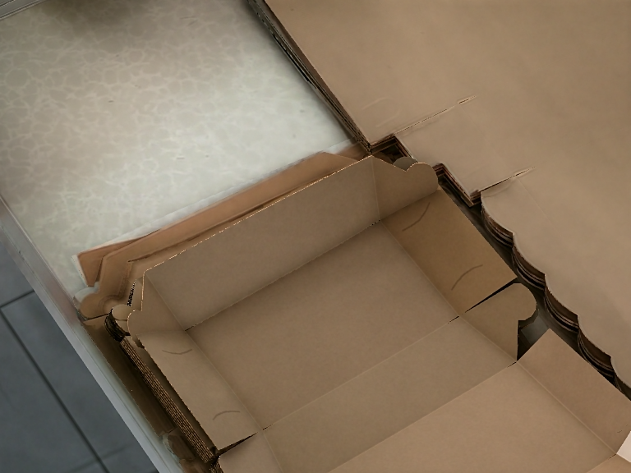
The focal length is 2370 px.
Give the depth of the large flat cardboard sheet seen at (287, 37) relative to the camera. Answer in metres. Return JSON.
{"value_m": 1.72}

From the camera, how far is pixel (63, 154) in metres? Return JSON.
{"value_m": 1.67}

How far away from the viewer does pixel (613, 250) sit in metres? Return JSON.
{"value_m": 1.62}

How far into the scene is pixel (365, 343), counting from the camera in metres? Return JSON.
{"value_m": 1.56}

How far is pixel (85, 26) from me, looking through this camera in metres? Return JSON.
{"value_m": 1.74}

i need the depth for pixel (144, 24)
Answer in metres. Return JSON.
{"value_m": 1.75}

